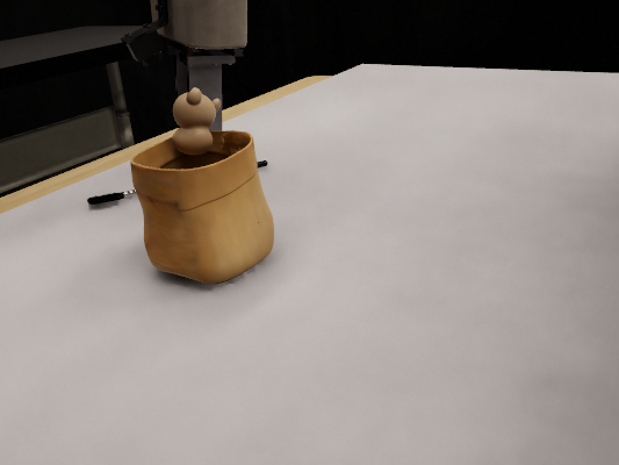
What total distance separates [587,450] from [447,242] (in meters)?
0.173

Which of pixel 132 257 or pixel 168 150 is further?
pixel 132 257

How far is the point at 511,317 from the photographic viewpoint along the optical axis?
29.6 cm

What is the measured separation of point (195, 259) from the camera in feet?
1.084

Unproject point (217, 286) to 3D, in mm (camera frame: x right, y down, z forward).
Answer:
(-56, 33, 344)

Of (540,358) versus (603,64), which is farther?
(603,64)

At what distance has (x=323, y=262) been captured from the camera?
0.361m

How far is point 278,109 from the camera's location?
0.716 meters

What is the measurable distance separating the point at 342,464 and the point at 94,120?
2.016 metres

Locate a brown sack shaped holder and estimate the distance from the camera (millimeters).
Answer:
(215, 228), 327 millimeters

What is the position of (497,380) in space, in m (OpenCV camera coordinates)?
(0.084, 0.066, 0.256)

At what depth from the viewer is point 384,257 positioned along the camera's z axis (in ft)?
1.185

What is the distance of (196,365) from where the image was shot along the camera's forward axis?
279mm

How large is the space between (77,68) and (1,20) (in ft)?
2.530

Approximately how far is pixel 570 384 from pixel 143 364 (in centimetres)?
20.0

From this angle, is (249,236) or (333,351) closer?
(333,351)

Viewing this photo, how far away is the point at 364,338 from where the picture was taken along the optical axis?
28.9 centimetres

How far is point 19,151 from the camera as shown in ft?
5.905
